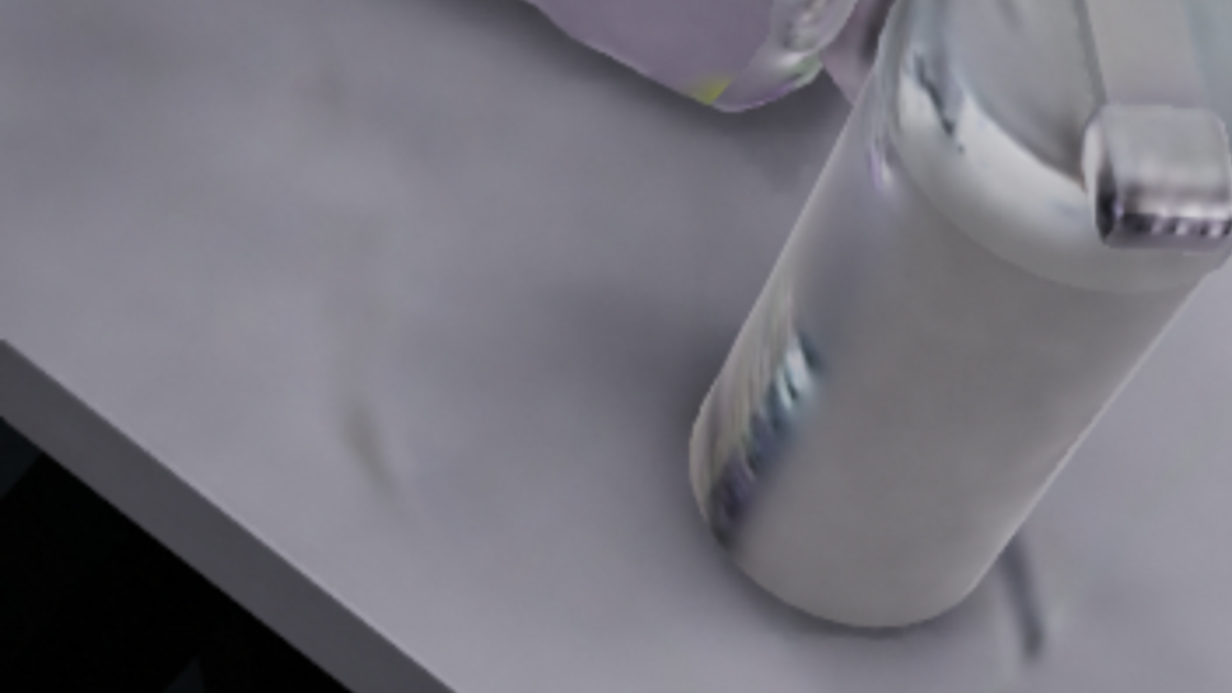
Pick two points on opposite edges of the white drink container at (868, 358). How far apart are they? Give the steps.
True size ≈ 6.8 cm
Edge pixels: (763, 294), (1056, 474)
Apparent size = √((1056 − 763)² + (474 − 294)²) = 344 px
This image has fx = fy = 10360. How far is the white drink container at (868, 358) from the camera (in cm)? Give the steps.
Depth = focal length × true size ÷ apparent size = 10360 × 6.8 ÷ 344 = 204.8 cm
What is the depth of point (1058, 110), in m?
1.948
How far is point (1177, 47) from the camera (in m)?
1.962
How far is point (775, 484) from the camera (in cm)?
203.8
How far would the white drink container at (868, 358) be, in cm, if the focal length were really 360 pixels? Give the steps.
Depth = focal length × true size ÷ apparent size = 360 × 6.8 ÷ 344 = 7.1 cm
